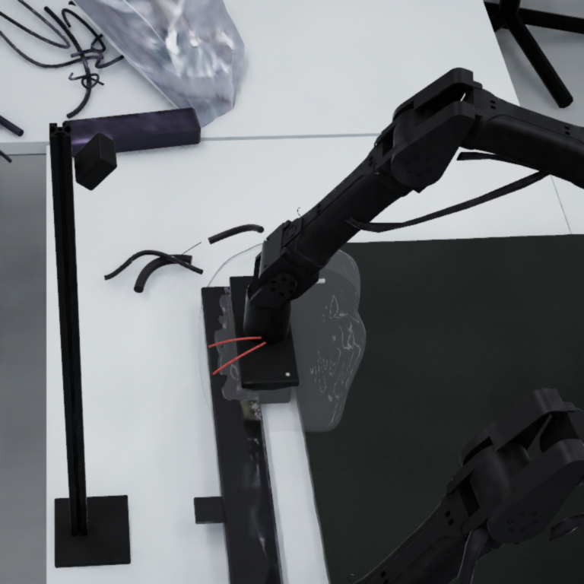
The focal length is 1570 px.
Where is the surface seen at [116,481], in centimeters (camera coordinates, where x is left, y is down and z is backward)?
(22.0, 23.8, -196.3)

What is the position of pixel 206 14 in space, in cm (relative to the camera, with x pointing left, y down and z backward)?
(14.0, -45.2, -255.6)

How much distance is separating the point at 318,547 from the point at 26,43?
43.54 inches

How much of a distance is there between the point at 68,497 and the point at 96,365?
0.22 m

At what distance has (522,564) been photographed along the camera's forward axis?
74.63 inches

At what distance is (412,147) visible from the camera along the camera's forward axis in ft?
5.96

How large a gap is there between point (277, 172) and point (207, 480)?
61.1 cm

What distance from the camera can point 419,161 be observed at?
6.012ft

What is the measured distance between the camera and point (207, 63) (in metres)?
2.51

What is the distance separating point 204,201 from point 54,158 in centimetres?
87.9

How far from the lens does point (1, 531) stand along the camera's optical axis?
278.4 centimetres

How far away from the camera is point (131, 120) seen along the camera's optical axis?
2.42 meters

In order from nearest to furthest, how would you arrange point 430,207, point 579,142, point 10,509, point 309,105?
point 579,142, point 430,207, point 309,105, point 10,509

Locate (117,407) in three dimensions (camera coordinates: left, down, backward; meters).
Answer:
(0.228, 0.152, -2.049)

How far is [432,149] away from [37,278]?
62.49 inches

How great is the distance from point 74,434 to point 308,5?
1.20m

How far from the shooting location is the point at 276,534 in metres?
1.89

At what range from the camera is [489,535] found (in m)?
1.48

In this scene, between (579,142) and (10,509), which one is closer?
(579,142)

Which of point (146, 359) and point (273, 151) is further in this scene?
point (273, 151)

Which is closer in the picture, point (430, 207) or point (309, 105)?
point (430, 207)

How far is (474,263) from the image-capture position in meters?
2.27

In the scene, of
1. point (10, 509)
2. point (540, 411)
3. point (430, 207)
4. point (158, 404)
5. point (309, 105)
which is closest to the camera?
point (540, 411)
